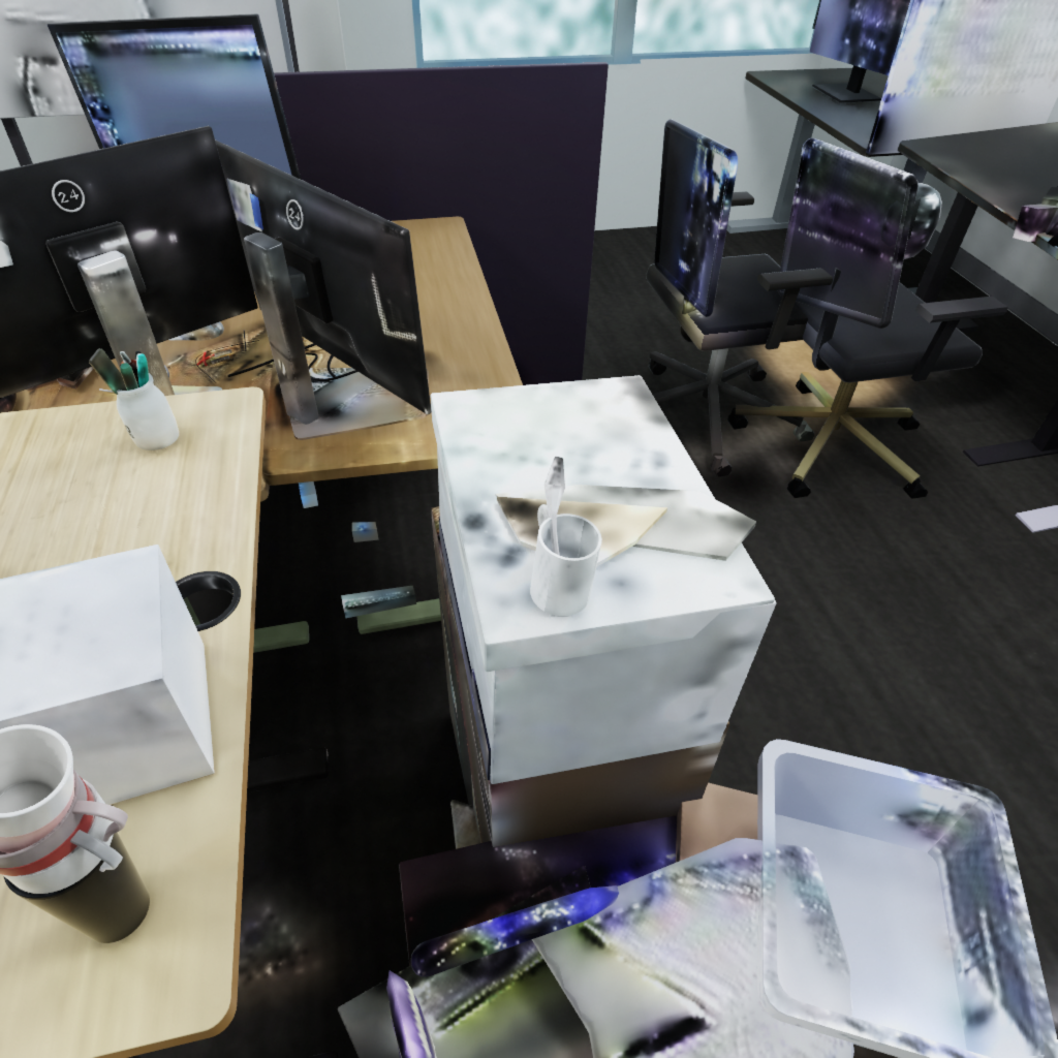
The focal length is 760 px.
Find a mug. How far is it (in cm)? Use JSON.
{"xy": [556, 590], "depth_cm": 80.5}
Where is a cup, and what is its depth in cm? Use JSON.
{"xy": [120, 819], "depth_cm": 53.1}
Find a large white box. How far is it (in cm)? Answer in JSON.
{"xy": [534, 416], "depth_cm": 111.2}
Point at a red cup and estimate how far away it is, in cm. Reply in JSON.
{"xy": [107, 851], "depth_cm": 52.7}
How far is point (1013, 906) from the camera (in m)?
0.993
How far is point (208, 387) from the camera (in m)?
1.582
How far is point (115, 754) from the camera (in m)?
0.675
